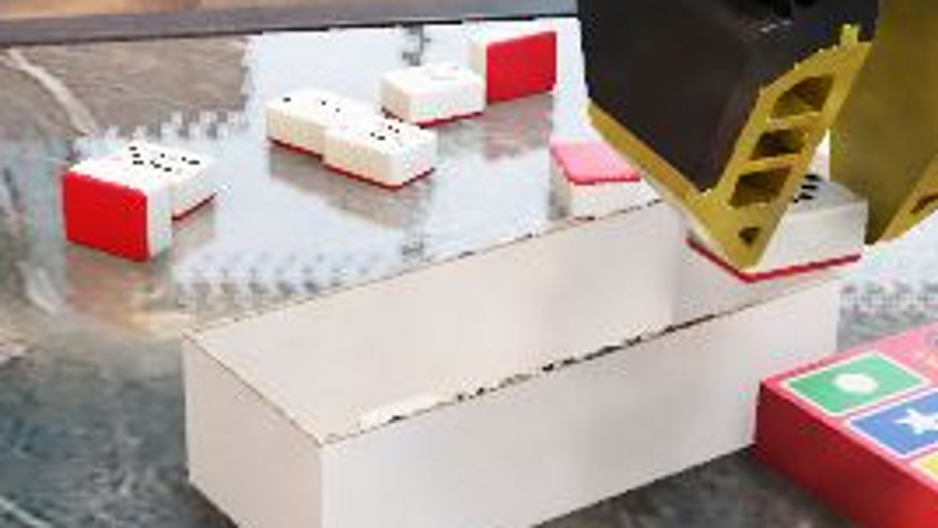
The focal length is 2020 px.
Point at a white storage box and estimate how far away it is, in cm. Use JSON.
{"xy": [274, 410], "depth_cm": 41.2}
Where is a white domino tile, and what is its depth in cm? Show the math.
Pixel: (404, 162)
Edge pixels: (325, 133), (436, 170)
Size in pixels = sqrt((436 - 325)^2 + (170 - 133)^2) = 117 px
Physical size ≈ 3.6 cm
Distance = focal length * physical size / size in pixels = 2020 * 3.6 / 117 = 62.2 cm
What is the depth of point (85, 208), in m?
0.563
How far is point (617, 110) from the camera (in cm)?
36.5
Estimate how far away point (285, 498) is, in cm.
41.8
